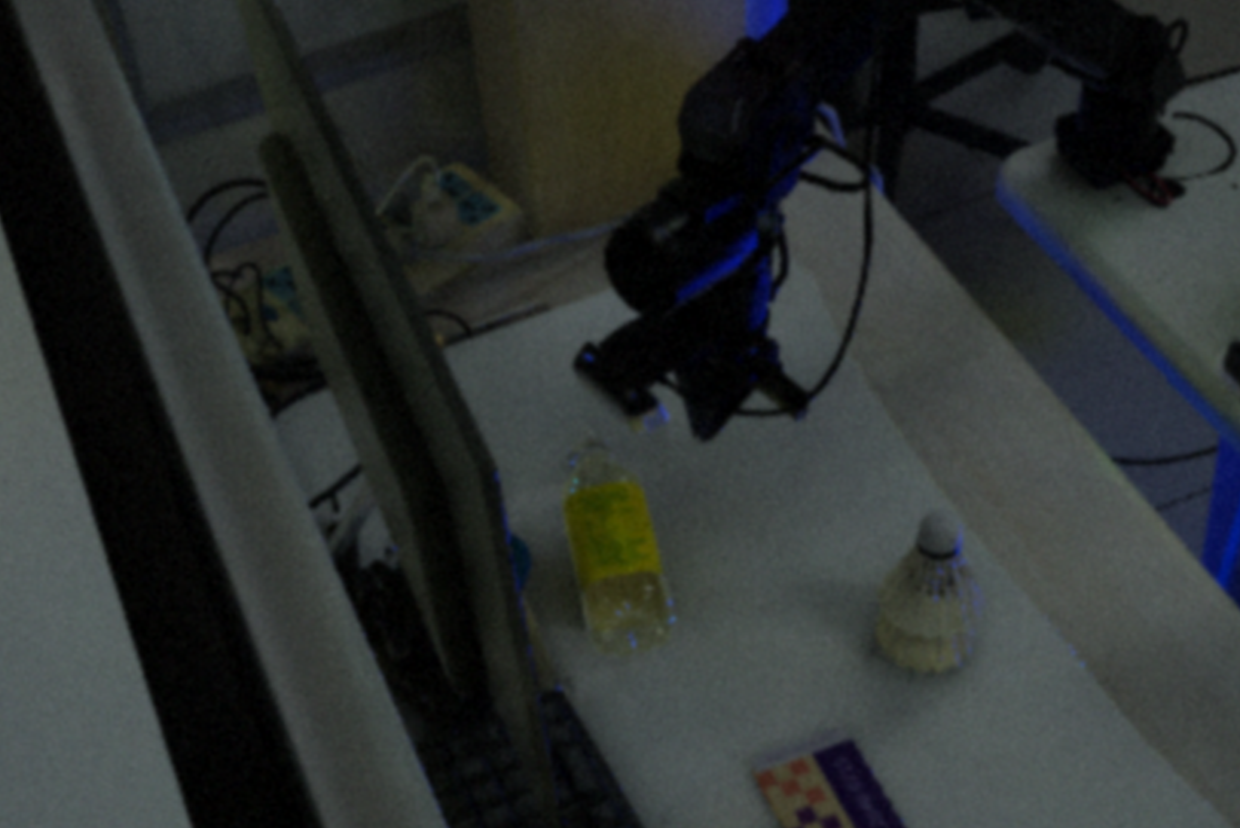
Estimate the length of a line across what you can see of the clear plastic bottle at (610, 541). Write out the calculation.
Physical span ≈ 5.4 cm
Opposite edges: (571, 551), (652, 532)
Span in the image = √((652 - 571)² + (551 - 532)²) = 83 px
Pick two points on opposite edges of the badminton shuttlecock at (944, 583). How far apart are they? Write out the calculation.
Physical span ≈ 5.9 cm
Opposite edges: (904, 558), (981, 607)
Span in the image = √((981 - 904)² + (607 - 558)²) = 91 px
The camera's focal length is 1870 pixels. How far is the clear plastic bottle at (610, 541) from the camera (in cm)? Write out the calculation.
Depth = focal length · physical span / span in the image = 1870 · 5.4 / 83 = 121.7 cm
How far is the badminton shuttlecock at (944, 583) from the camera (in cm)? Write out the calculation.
Depth = focal length · physical span / span in the image = 1870 · 5.9 / 91 = 121.2 cm
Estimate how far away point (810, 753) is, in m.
1.15
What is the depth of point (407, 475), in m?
0.97
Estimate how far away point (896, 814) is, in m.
1.11
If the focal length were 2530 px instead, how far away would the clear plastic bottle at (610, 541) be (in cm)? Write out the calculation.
Depth = focal length · physical span / span in the image = 2530 · 5.4 / 83 = 164.6 cm
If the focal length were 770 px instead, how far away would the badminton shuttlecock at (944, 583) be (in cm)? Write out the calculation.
Depth = focal length · physical span / span in the image = 770 · 5.9 / 91 = 49.9 cm
